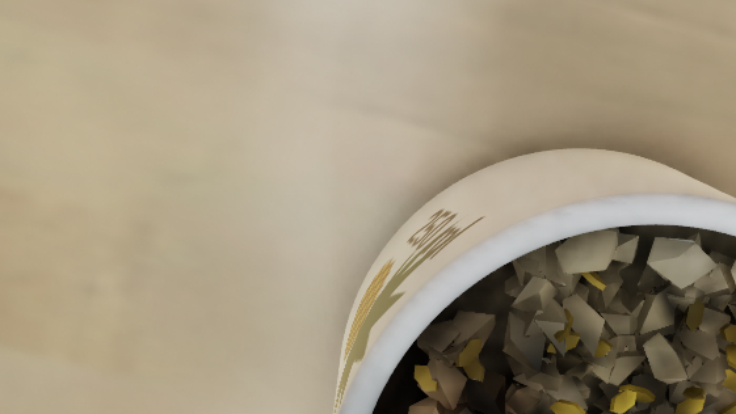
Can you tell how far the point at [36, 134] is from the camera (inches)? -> About 8.6 inches from the camera.
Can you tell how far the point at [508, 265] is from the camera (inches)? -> About 7.3 inches from the camera.
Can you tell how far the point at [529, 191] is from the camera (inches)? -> About 7.3 inches from the camera.
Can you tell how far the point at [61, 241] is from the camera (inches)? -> About 8.7 inches from the camera.
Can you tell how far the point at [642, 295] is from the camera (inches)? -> About 7.2 inches from the camera.
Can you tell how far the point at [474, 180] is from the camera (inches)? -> About 8.3 inches from the camera.
